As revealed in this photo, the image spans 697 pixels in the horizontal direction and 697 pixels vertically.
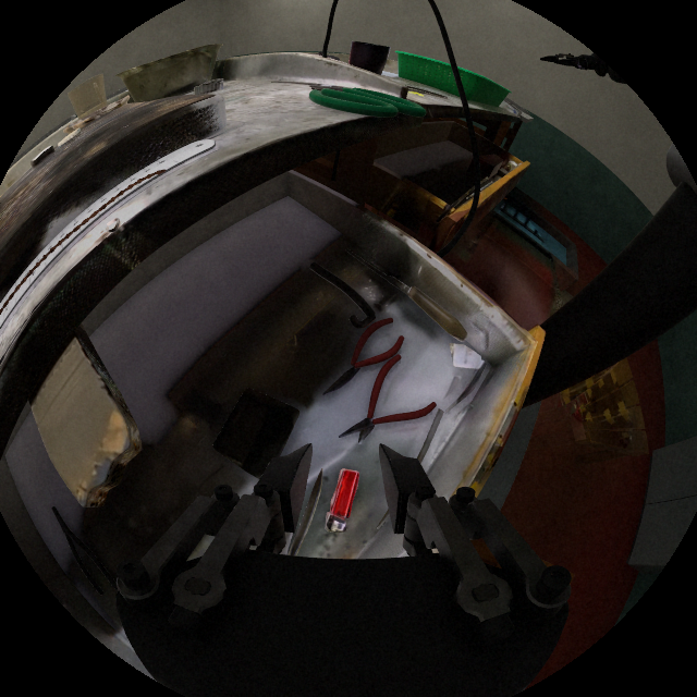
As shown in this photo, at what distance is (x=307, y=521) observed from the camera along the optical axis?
0.24 meters

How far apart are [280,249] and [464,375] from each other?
31.9cm

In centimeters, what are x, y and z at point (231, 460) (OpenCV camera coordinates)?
(-11.9, 11.4, 23.6)

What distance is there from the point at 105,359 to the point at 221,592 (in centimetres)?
36.4

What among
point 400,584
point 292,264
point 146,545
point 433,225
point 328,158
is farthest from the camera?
point 328,158

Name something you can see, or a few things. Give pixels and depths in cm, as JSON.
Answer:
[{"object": "red lighter", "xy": [342, 492], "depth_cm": 25.5}, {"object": "tan block", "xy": [90, 413], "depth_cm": 6.8}, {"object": "ruler", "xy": [179, 158], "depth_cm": 10.0}, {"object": "dark board", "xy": [143, 145], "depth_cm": 8.4}, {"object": "black block", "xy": [265, 437], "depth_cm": 25.5}, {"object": "red pliers", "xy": [366, 427], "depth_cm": 29.0}]

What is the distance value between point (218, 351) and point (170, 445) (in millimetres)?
125

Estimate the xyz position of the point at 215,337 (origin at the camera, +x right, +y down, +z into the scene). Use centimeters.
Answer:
(-16.0, -1.4, 29.1)

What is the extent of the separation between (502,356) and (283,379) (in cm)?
30.0

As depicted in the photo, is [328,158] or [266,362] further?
[328,158]

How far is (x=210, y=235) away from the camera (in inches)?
13.20

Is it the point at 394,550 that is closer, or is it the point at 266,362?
the point at 394,550

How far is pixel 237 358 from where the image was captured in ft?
0.95

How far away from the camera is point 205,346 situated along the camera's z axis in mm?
284

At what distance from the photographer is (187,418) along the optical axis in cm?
25.1

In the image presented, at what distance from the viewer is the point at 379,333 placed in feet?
1.12

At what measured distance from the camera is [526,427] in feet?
2.31

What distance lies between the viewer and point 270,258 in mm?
348
